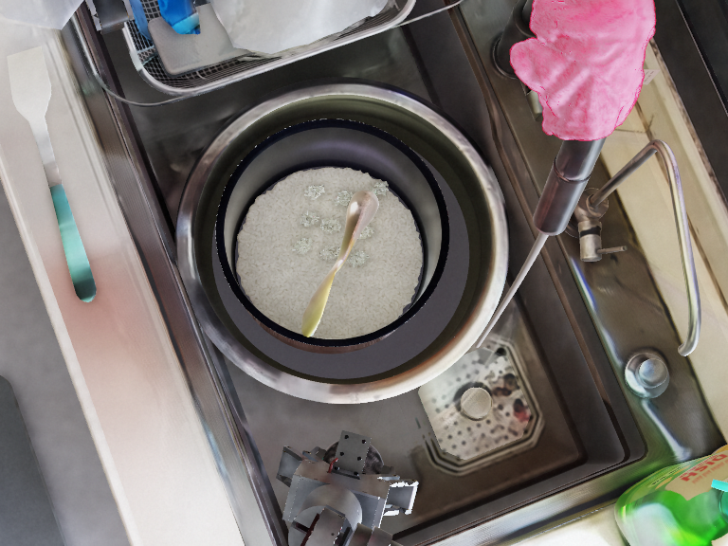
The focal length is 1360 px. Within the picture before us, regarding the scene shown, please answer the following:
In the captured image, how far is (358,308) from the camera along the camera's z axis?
146.8 centimetres

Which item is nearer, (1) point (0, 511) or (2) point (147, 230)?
(2) point (147, 230)

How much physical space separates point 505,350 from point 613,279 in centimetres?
22.6

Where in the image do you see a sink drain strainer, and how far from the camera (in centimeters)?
(466, 408), 147.5 centimeters

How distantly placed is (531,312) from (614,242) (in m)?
0.195

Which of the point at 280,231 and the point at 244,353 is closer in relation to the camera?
the point at 244,353

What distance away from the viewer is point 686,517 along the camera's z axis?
1053mm

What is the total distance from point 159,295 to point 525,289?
418 millimetres

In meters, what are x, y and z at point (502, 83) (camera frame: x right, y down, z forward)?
(0.137, -0.186, 1.339)

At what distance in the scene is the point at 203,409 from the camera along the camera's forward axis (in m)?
1.254

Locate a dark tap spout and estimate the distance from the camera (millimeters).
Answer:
[565, 188], 1025 millimeters

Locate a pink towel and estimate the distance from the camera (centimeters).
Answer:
(587,47), 92.5 centimeters

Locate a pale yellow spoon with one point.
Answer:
(369, 202)

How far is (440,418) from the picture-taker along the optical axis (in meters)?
1.478

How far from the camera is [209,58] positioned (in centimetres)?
136.3

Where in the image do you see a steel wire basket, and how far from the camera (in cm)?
[244,68], 136.1 cm

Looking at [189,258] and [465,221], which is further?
[465,221]

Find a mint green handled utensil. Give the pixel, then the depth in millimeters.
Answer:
(24, 71), 1307 millimeters

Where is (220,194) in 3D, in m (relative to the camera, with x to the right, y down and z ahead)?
(-0.157, -0.086, 1.489)

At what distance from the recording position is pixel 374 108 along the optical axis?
4.887 ft

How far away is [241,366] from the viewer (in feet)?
4.551

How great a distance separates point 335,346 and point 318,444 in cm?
16.9

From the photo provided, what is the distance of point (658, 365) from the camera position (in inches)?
49.86
